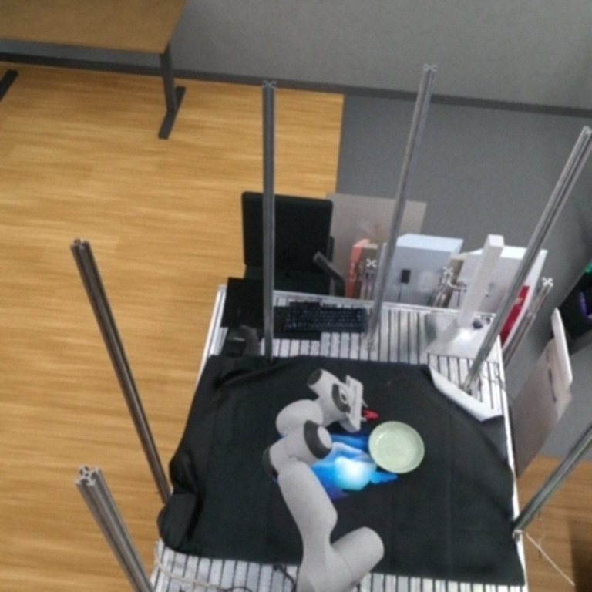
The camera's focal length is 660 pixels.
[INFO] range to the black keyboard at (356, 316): 2.76 m
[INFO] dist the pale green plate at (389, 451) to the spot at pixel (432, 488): 0.19 m
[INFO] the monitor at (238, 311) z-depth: 2.57 m
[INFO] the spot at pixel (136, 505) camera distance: 3.00 m
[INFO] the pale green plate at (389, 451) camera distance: 2.40 m
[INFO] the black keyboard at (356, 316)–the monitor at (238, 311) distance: 0.51 m
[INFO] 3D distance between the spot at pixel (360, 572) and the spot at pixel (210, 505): 0.67 m
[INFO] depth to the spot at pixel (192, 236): 4.06 m
